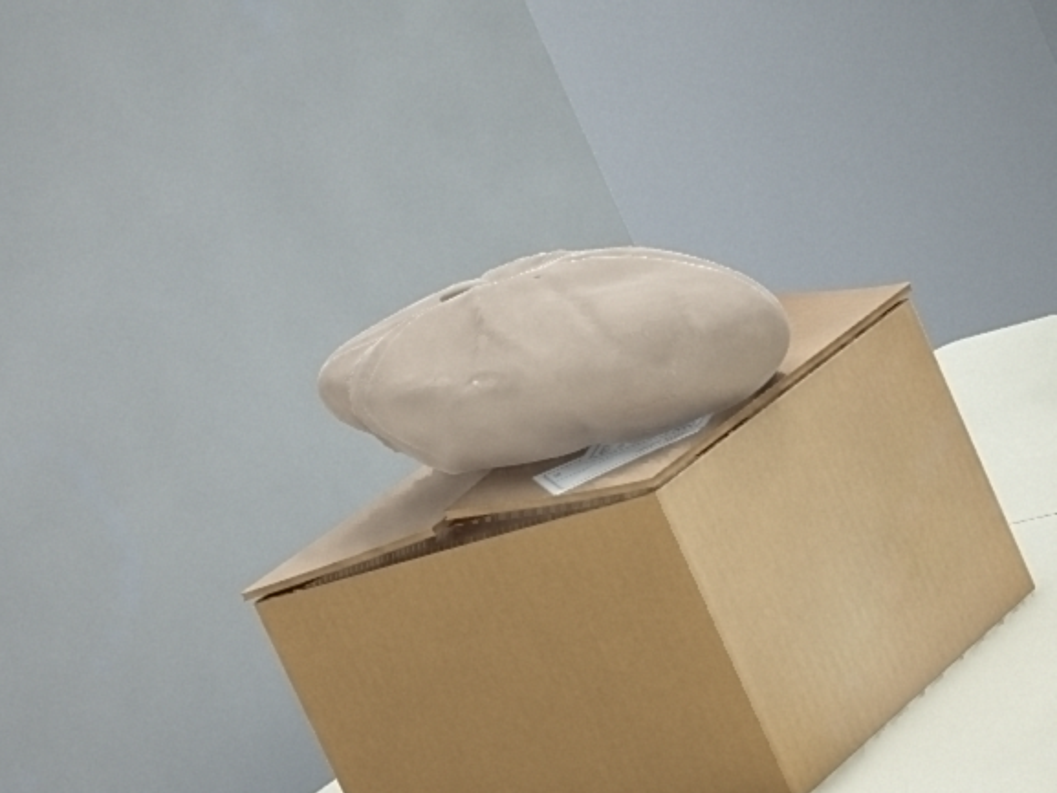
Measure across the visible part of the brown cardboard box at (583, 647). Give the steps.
Physical size ≈ 32.6 cm
Opposite edges: (333, 771), (977, 453)
Apparent size = √((977 - 333)² + (771 - 453)²) = 718 px
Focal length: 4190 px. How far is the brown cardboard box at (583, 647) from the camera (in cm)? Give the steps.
Depth = focal length × physical size / apparent size = 4190 × 32.6 / 718 = 190.2 cm
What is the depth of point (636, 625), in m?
1.770
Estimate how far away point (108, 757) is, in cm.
216.3
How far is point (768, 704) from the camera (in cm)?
176.1
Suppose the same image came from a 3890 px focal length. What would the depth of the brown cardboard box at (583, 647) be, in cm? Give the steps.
Depth = focal length × physical size / apparent size = 3890 × 32.6 / 718 = 176.6 cm
